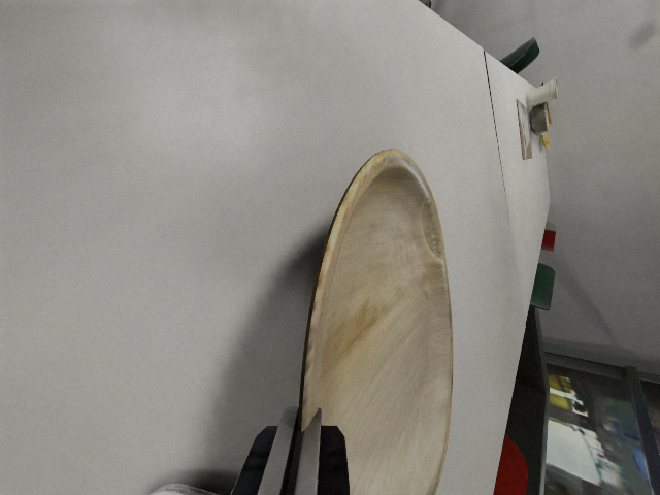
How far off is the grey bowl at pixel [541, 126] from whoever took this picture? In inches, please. 40.0 inches.
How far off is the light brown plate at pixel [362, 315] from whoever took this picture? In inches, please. 5.8 inches.
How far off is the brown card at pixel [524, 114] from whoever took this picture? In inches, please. 35.8 inches.
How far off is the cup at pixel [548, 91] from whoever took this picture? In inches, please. 36.9 inches.
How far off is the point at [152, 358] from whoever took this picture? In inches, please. 3.7 inches.
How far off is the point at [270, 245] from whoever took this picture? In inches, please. 5.3 inches.
